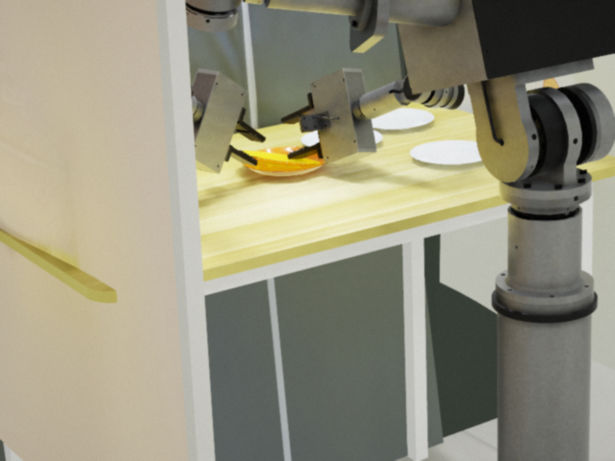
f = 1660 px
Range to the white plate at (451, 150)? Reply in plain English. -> Its depth is about 2.86 m.
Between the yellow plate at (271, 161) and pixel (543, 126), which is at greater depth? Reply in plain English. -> The yellow plate at (271, 161) is further away.
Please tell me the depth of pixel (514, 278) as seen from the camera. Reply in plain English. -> Its depth is about 2.26 m.
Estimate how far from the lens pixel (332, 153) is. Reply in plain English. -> Roughly 2.73 m.
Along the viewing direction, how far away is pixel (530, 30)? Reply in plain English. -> About 2.11 m from the camera.
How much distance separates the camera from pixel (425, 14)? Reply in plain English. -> Its depth is about 2.09 m.
